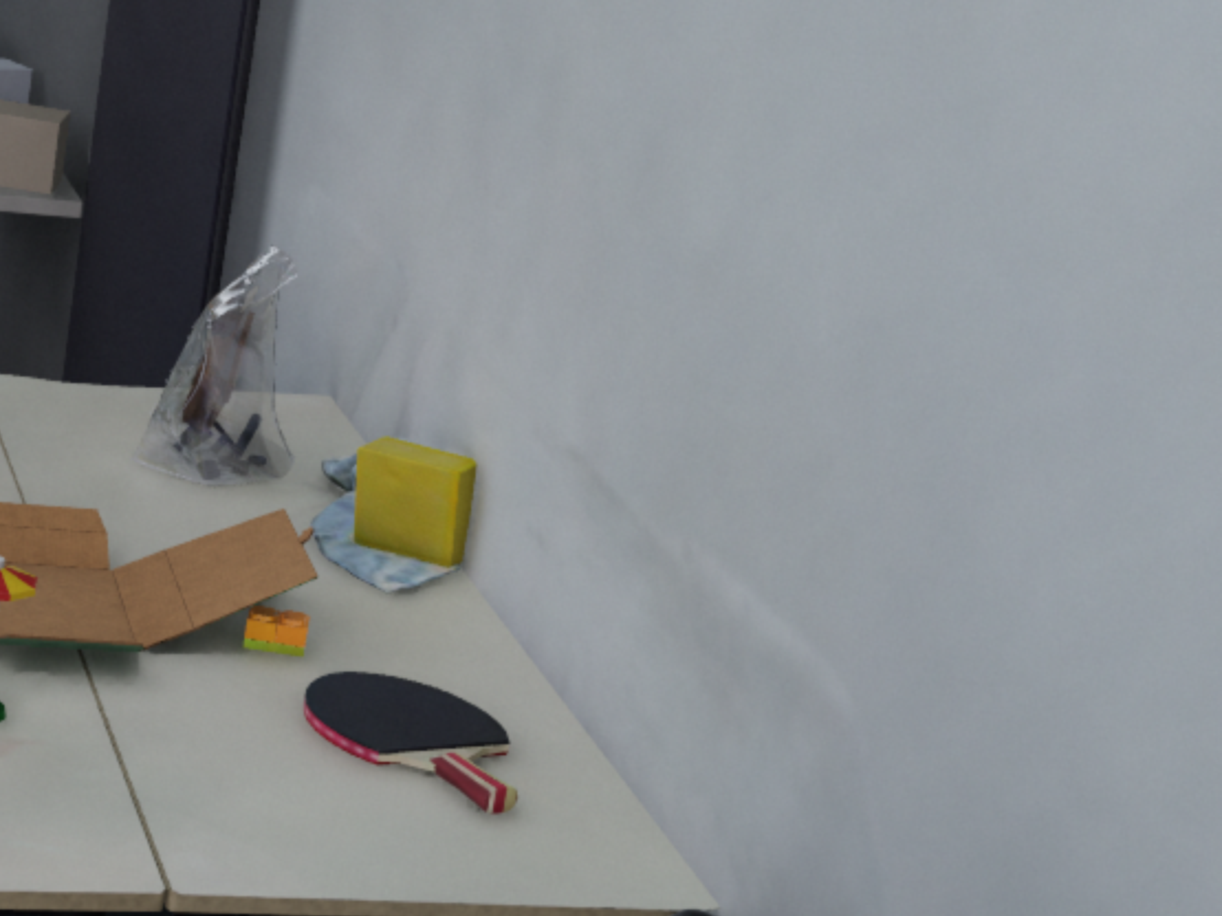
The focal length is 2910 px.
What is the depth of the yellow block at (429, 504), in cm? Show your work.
Actual span: about 11.3 cm
Edges: (357, 486), (470, 515)
Span in pixels = sqrt((470 - 357)^2 + (515 - 486)^2) = 117 px
Depth = focal length * actual span / span in pixels = 2910 * 11.3 / 117 = 281.1 cm
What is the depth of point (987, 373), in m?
1.861
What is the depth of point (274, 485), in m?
2.984
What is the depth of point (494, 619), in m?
2.715
